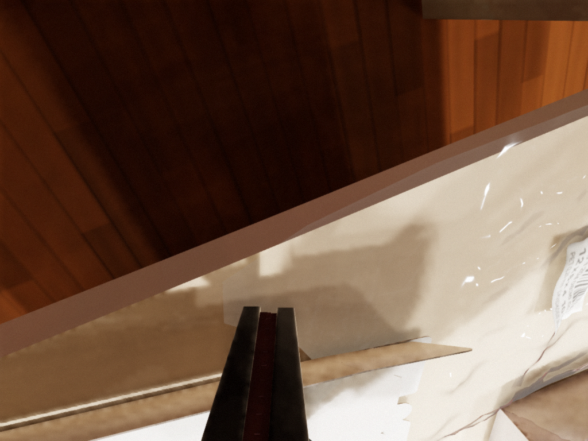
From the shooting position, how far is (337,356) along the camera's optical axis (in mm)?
144

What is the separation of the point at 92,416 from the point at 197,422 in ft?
0.135

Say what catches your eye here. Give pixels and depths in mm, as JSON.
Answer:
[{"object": "white paper box sheet", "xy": [354, 412], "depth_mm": 173}]

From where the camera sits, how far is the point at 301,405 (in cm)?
7.1

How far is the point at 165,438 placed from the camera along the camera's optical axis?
0.472ft

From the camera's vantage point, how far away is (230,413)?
2.72 inches

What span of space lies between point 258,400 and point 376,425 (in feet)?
0.451

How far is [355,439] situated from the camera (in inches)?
7.27

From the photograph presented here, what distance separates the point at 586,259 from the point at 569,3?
22.02 inches

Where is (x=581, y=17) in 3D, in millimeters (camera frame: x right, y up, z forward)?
(408, 288, 522)

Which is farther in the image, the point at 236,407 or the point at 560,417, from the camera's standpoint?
the point at 560,417

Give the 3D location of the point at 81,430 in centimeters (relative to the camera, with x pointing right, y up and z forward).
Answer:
(-5.8, -5.8, 10.1)

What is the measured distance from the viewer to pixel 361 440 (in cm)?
18.7

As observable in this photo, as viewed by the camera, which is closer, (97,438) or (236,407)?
(236,407)

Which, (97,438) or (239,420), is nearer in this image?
(239,420)

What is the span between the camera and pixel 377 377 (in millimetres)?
165

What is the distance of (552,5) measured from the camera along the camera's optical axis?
554 mm
